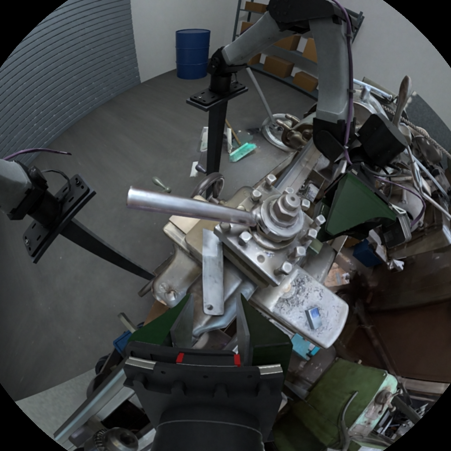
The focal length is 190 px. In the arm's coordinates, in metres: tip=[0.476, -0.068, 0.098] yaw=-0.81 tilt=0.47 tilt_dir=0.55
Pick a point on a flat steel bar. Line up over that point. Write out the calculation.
Flat steel bar: at (212, 297)
Spot straight below the gripper: (214, 305)
Gap right in the image ≈ -0.002 m
Gap up in the image ≈ 0.009 m
Image right, in the arm's axes = (cos(yaw), sin(yaw)) = (cos(-0.81), sin(-0.81)) = (0.689, -0.724)
Image up, in the arm's axes = (-sin(yaw), cos(yaw)) = (0.724, 0.689)
Move = gap right · image right + gap up · image up = -0.002 · (0.689, -0.724) + 0.009 · (0.724, 0.689) = (0.005, 0.008) m
Target = tip + move = (0.476, -0.068) + (0.005, 0.008) = (0.481, -0.060) m
Distance to move = √(0.005² + 0.008²) = 0.009 m
Lined up before moving (within 0.02 m)? 0.009 < 0.02, so yes
